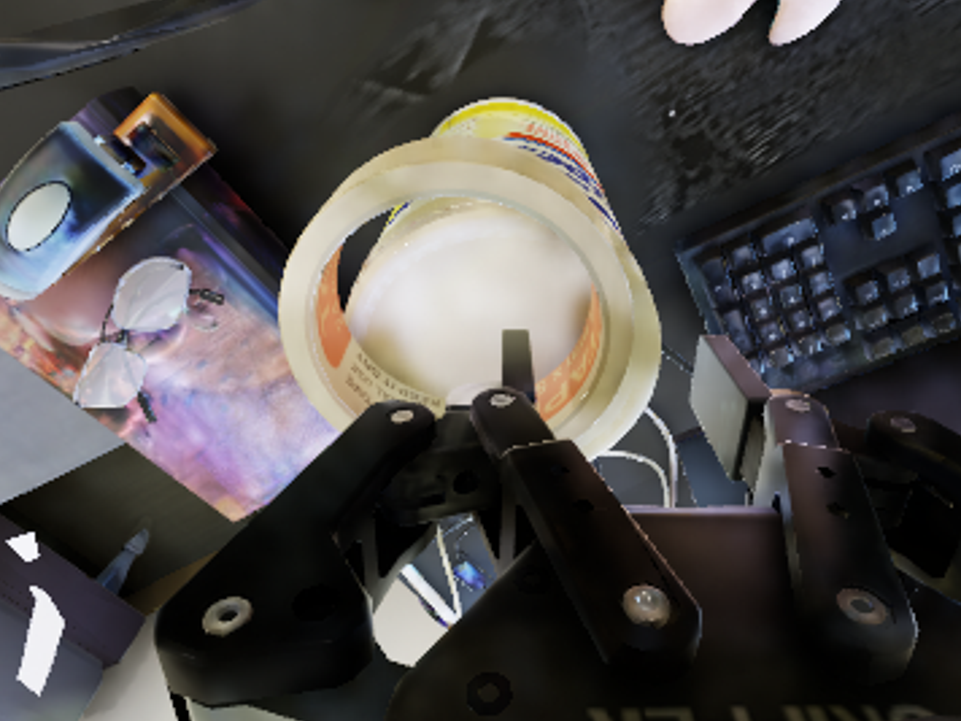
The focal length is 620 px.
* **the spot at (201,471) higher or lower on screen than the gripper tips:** lower
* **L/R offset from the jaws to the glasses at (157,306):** left: 8.8 inches
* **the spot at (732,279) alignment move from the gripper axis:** right: 4.5 inches, down: 2.1 inches
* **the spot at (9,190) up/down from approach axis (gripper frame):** up: 1.1 inches
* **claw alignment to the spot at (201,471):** left: 9.6 inches, down: 7.2 inches
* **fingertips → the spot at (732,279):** 10.1 inches
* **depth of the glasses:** 13.6 inches
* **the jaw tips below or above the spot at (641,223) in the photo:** below
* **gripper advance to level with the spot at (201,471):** 8.4 inches
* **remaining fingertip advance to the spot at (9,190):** 4.3 inches
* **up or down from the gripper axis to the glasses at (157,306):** down
